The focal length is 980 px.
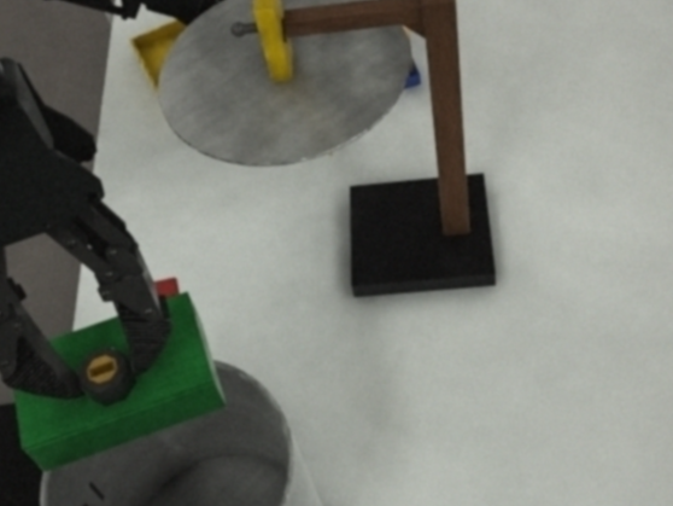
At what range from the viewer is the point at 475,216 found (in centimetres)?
83.5

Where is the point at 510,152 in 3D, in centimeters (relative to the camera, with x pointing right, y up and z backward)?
(16.0, 9.2, -89.6)

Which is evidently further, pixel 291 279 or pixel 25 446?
pixel 291 279

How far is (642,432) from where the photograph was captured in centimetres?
72.0

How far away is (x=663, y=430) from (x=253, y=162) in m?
0.360

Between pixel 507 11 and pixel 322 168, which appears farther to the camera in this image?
pixel 507 11

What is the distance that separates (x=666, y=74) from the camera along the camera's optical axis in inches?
36.42

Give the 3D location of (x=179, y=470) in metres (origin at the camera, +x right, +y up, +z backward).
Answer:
(-0.121, -0.167, -0.747)

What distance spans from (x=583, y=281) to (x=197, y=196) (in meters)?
0.363

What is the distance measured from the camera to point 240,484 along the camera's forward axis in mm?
736

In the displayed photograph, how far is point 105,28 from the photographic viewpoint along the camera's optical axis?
7.442 ft

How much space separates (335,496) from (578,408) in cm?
19.5

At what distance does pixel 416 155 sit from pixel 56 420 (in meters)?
0.472

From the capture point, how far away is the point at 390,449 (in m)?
0.741

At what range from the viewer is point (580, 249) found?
2.701ft

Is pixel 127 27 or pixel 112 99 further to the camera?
pixel 127 27

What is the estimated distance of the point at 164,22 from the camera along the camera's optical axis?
3.539ft
